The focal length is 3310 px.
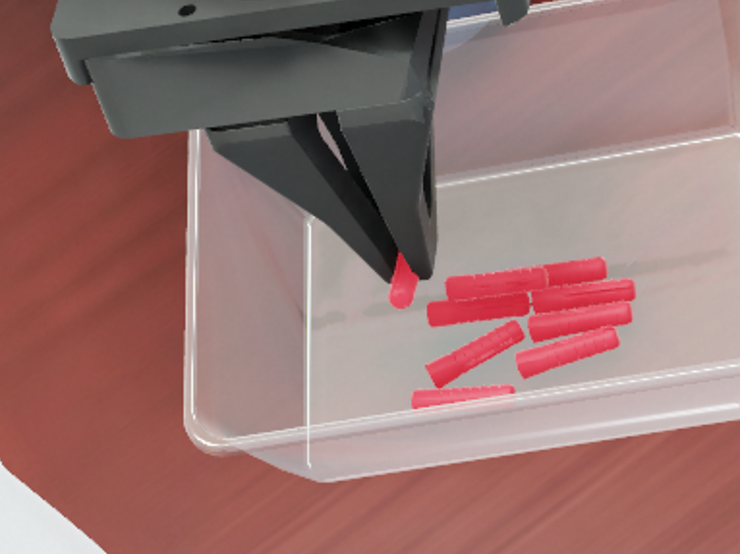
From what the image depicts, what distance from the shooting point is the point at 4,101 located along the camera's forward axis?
0.89m

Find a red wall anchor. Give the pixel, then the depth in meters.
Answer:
(398,292), 0.760 meters

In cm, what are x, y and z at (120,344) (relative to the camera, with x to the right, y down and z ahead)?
(-6.4, 1.7, 84.5)

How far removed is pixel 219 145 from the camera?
714mm

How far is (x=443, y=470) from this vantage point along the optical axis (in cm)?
79.8

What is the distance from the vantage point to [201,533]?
2.659ft

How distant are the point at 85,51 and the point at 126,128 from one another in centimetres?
2.1

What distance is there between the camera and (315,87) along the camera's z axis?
2.304 ft

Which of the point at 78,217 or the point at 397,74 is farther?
the point at 78,217

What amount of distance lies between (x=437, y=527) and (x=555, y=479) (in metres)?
0.03

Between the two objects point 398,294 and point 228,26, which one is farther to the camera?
point 398,294

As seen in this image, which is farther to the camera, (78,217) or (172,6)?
(78,217)

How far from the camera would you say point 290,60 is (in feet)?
2.30

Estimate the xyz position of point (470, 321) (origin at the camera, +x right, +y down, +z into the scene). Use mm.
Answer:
(25, 11, 809)

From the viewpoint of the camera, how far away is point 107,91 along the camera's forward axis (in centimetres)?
70.7

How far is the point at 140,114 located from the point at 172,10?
0.086ft

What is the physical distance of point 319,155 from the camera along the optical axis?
72.5cm
